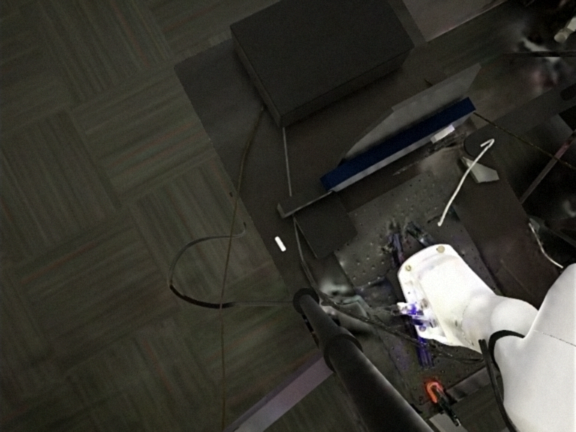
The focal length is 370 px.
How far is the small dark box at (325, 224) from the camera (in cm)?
83.8
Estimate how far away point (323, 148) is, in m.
0.897
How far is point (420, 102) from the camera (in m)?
0.579
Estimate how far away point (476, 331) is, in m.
0.630
